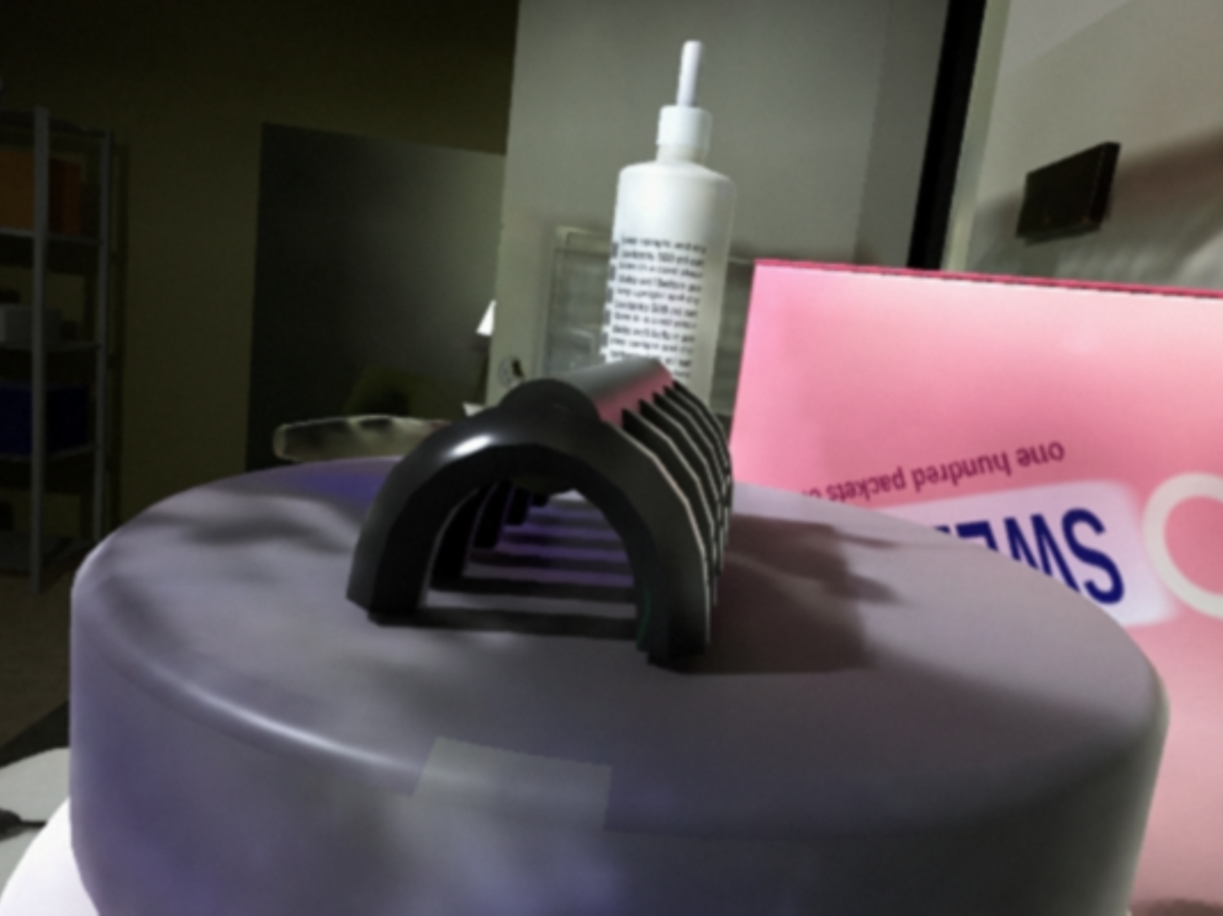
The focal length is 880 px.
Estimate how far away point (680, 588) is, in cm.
5.1
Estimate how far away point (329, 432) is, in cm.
29.6
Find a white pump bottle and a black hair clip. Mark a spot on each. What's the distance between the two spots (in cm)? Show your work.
White pump bottle: at (678, 226), depth ≈ 55.9 cm
Black hair clip: at (579, 418), depth ≈ 5.1 cm
Difference in the image plane ≈ 14.4 cm
Depth difference = 55.9 - 5.1 = 50.8 cm
Straight-line distance = √(difference in the image plane² + depth difference²) = √(14.4² + 50.8²) = 52.8 cm
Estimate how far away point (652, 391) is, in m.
0.07
